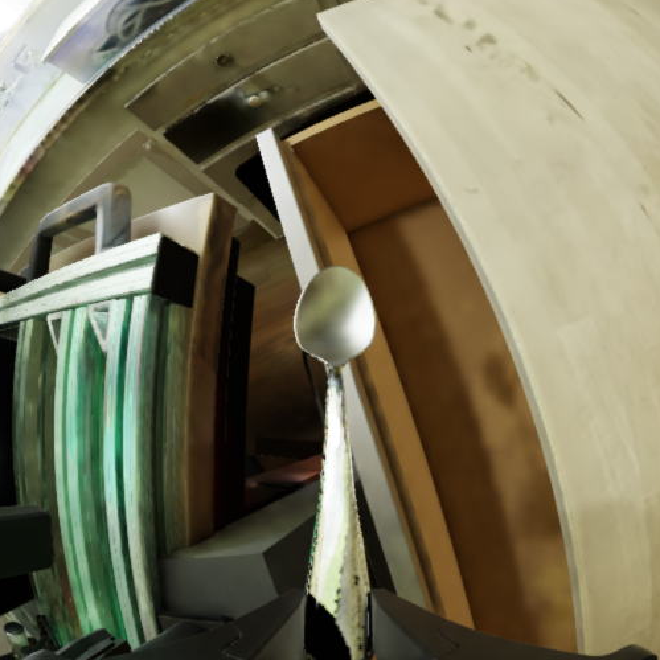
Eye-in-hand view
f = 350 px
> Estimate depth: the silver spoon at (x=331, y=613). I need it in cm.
7.5 cm
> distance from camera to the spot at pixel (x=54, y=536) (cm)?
24.0 cm
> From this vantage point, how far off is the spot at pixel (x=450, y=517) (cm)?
34.3 cm
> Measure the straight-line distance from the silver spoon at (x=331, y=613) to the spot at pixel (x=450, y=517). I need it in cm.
33.0 cm
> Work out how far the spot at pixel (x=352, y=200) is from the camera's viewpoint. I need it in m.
0.394 m
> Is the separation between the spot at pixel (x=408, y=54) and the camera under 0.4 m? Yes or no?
yes
